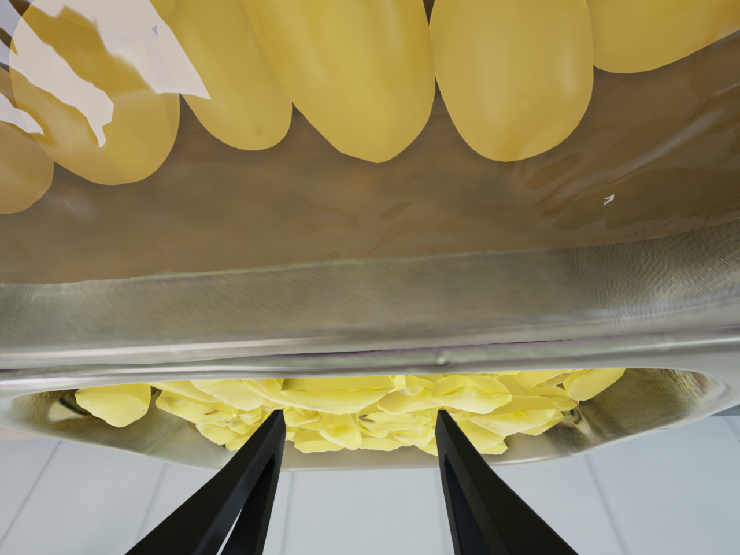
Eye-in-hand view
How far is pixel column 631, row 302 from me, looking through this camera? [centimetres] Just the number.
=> 7.7
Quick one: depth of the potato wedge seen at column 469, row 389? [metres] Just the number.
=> 0.154
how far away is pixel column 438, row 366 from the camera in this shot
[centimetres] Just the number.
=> 8.3
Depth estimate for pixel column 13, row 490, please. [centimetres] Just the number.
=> 56.3
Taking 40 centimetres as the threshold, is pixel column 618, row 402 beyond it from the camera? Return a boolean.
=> false
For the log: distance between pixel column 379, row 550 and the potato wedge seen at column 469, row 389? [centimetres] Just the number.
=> 46.7
